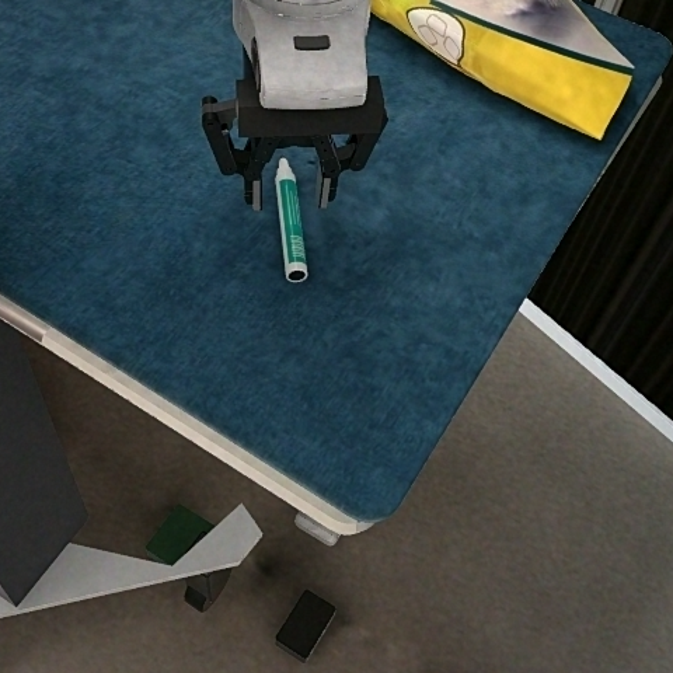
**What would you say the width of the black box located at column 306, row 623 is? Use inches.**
2.1 inches

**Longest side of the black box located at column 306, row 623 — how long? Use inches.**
3.4 inches

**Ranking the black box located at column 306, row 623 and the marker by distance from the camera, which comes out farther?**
The black box

